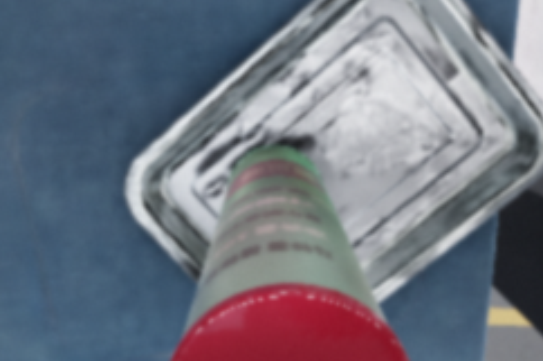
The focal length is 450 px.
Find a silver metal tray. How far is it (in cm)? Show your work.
Position in the image: (409, 99)
Edges: (254, 51), (426, 266)
Span in pixels = sqrt((426 - 254)^2 + (266 - 51)^2) = 275 px
Actual span: about 18.7 cm
Depth = focal length * actual span / span in pixels = 450 * 18.7 / 275 = 30.6 cm
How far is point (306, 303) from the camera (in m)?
0.114
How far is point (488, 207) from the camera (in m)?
0.302
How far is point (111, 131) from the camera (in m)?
0.310
